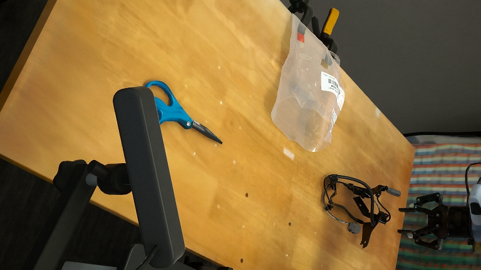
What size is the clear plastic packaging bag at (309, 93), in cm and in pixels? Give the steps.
Actual size ≈ 24.1 cm
Edge pixels: (299, 144), (321, 41)
Size in the image = √((321 − 299)² + (144 − 41)²) = 105 px
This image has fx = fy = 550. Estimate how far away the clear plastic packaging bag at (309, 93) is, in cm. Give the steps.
Depth = focal length × actual size / size in the image = 550 × 24.1 / 105 = 126.2 cm
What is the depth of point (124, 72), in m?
0.928
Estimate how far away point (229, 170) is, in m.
1.106
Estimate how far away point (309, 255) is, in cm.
129.2
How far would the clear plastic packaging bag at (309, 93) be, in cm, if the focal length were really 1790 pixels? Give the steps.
Depth = focal length × actual size / size in the image = 1790 × 24.1 / 105 = 410.8 cm
